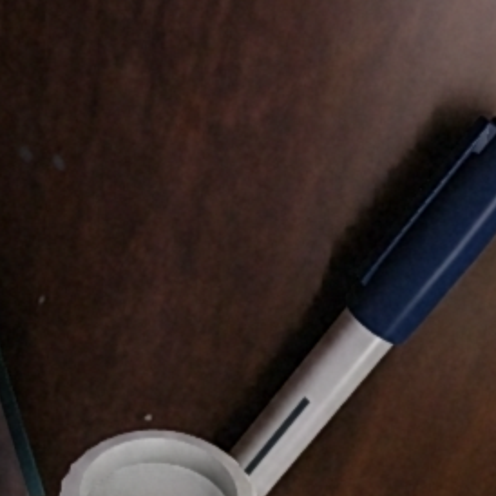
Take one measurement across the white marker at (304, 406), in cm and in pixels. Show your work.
Actual span ≈ 1.0 cm
Edge pixels: (281, 387), (325, 424)
Span in the image = √((325 - 281)² + (424 - 387)²) = 57 px
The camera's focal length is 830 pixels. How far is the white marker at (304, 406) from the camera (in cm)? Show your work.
Depth = focal length × actual span / span in the image = 830 × 1.0 / 57 = 14.6 cm
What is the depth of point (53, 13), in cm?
13.5
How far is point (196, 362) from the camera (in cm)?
15.9
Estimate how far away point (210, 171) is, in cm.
14.5
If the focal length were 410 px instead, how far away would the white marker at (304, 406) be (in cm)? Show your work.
Depth = focal length × actual span / span in the image = 410 × 1.0 / 57 = 7.2 cm
